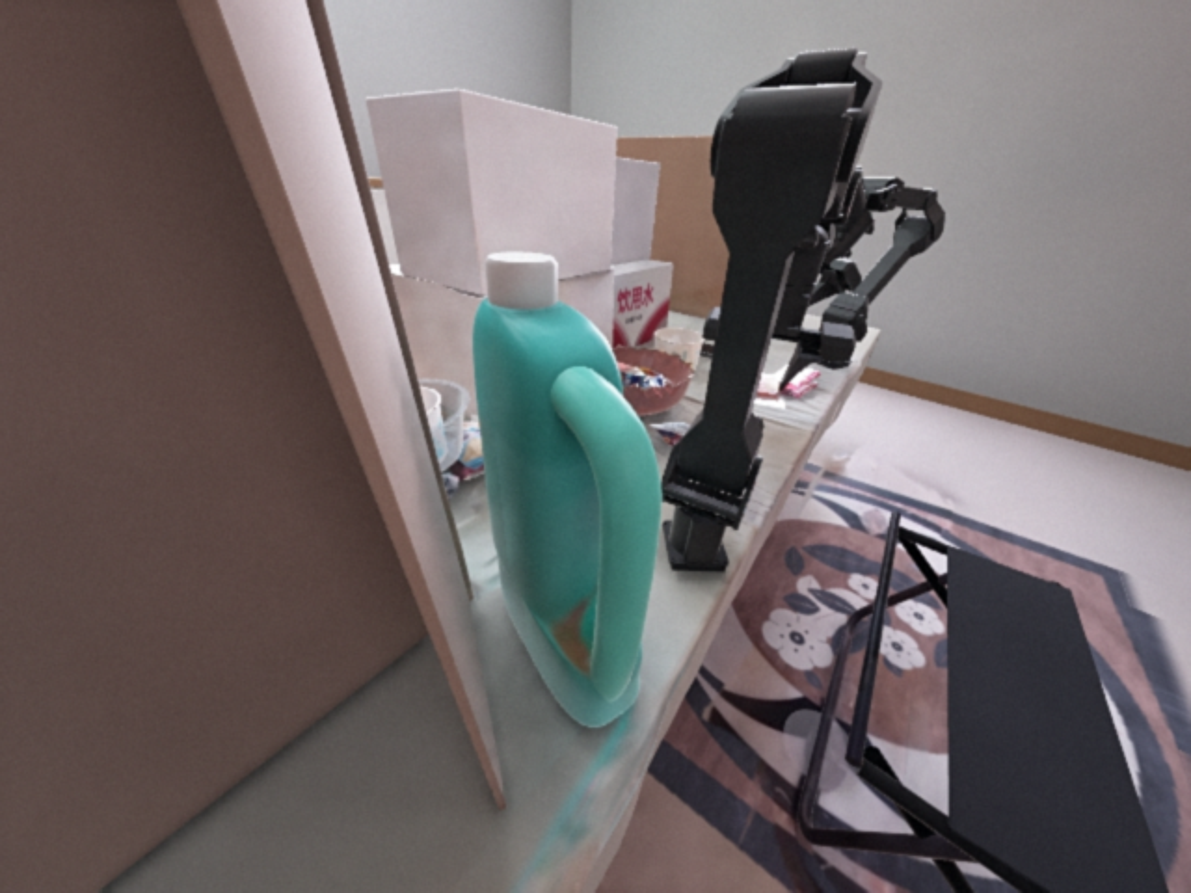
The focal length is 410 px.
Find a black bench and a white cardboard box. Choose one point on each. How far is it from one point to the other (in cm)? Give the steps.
Black bench: pixel (1035, 681), depth ≈ 55.4 cm
White cardboard box: pixel (512, 172), depth ≈ 53.8 cm
Gap across the image ≈ 98.4 cm
Depth gap = 55.4 - 53.8 = 1.6 cm
Straight-line distance = sqrt(gap across the image^2 + depth gap^2) = sqrt(98.4^2 + 1.6^2) = 98.4 cm
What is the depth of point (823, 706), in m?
0.810
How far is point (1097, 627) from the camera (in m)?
0.993
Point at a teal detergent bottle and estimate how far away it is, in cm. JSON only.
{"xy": [538, 432], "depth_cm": 21.5}
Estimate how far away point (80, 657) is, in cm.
18.7
